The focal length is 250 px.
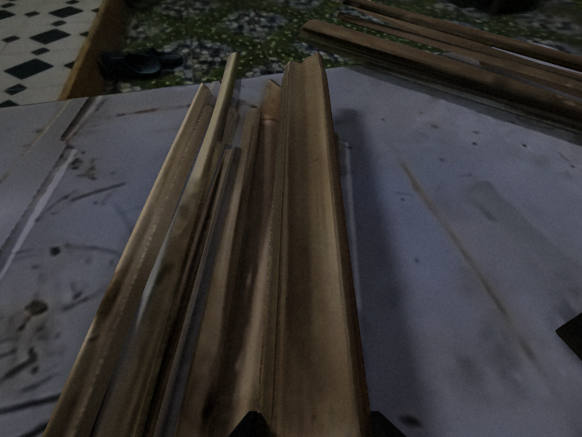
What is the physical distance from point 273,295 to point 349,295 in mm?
33

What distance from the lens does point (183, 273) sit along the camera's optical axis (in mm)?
148

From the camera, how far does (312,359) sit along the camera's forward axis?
9.6cm

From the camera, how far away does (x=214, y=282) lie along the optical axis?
0.140 metres

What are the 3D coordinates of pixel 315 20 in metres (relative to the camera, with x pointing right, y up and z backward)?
(0.036, 0.274, -0.343)

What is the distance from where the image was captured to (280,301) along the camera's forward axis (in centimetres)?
10.5

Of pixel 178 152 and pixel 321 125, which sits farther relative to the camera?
pixel 178 152

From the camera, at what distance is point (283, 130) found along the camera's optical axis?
0.558 ft

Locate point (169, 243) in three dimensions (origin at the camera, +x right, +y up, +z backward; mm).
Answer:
(-77, -16, -159)

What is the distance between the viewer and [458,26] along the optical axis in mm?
277

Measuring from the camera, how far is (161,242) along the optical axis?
0.171 meters

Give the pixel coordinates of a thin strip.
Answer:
(178,372)

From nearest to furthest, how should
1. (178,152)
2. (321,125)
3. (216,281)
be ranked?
(216,281)
(321,125)
(178,152)

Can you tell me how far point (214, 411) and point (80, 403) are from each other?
0.202 ft

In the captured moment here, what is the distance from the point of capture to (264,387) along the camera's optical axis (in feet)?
0.291

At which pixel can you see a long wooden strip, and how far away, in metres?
(307, 241), 0.125 metres

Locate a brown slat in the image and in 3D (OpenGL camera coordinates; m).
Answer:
(358, 42), at (0.085, 0.219, -0.305)

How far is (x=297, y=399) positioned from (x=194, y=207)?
0.437ft

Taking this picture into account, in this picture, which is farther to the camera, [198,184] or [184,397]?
[198,184]

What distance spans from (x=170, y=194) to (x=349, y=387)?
17.1 cm
